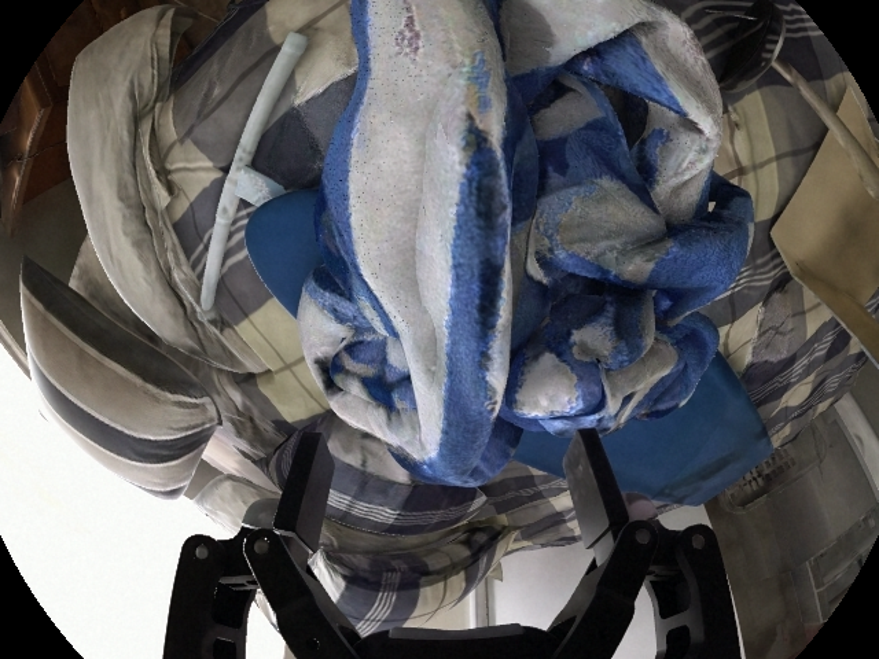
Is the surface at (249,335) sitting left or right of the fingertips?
left

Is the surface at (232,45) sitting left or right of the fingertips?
left

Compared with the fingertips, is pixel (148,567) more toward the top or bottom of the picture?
bottom

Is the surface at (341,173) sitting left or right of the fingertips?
left

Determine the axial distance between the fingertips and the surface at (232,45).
24.5 cm

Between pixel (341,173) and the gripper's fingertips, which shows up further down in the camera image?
the gripper's fingertips

